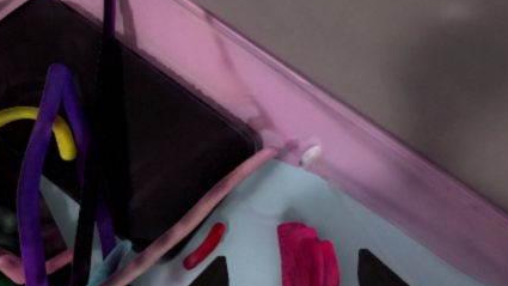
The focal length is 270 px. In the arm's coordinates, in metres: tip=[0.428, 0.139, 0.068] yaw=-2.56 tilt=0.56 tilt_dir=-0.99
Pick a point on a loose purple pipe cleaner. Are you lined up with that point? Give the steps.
Loose purple pipe cleaner: at (60, 73)
Going straight down, the gripper lands at: (292, 246)
Gap right in the picture ≈ -0.111 m
Gap up in the picture ≈ 0.090 m
Picture right, in the arm's axes = (cos(yaw), sin(yaw)) = (cos(-2.56), sin(-2.56)) = (-0.836, -0.549)
Picture up, in the arm's axes = (-sin(yaw), cos(yaw)) = (0.549, -0.836)
Move = gap right × picture right + gap up × picture up = -0.111 × (-0.836, -0.549) + 0.090 × (0.549, -0.836) = (0.142, -0.014) m
Goal = tip + move = (0.428, 0.139) + (0.142, -0.014) = (0.570, 0.125) m
Length of the move = √(0.142² + (-0.014)²) = 0.143 m
Lined up (within 0.02 m)? 0.143 ≥ 0.02, so no
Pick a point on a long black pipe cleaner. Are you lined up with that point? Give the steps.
Long black pipe cleaner: at (81, 241)
Going straight down, the gripper lands at: (292, 246)
Gap right in the picture ≈ -0.097 m
Gap up in the picture ≈ 0.010 m
Picture right, in the arm's axes = (cos(yaw), sin(yaw)) = (cos(-2.56), sin(-2.56)) = (-0.836, -0.549)
Picture up, in the arm's axes = (-sin(yaw), cos(yaw)) = (0.549, -0.836)
Move = gap right × picture right + gap up × picture up = -0.097 × (-0.836, -0.549) + 0.010 × (0.549, -0.836) = (0.087, 0.045) m
Goal = tip + move = (0.428, 0.139) + (0.087, 0.045) = (0.515, 0.184) m
Length of the move = √(0.087² + 0.045²) = 0.098 m
Lined up (within 0.02 m)? 0.098 ≥ 0.02, so no
